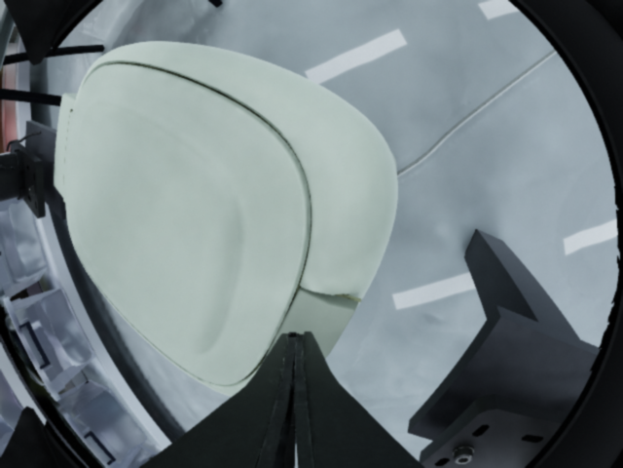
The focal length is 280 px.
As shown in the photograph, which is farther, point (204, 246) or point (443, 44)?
point (443, 44)

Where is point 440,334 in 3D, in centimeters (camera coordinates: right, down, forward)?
(26.8, 20.9, 52.0)

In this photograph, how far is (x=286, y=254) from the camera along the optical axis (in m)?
0.117

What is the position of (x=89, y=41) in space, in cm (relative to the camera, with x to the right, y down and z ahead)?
(-89.4, -77.3, 69.5)

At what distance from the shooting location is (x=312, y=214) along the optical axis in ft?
0.361

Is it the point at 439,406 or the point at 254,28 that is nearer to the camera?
the point at 439,406

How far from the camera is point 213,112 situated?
4.39 inches

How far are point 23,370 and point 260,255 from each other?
194.4cm

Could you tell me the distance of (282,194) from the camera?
110 mm

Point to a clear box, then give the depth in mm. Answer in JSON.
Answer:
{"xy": [33, 324], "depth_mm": 645}

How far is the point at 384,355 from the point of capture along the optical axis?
1.902ft

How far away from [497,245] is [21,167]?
26.76 inches

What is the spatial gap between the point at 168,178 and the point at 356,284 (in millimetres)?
103

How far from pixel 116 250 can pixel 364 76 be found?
0.467 m

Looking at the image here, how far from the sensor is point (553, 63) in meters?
0.306

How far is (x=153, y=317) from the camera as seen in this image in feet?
0.534

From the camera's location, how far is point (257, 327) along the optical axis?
134 mm

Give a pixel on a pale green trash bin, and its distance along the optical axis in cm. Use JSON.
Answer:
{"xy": [204, 267], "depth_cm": 13.0}

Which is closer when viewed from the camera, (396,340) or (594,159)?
(594,159)
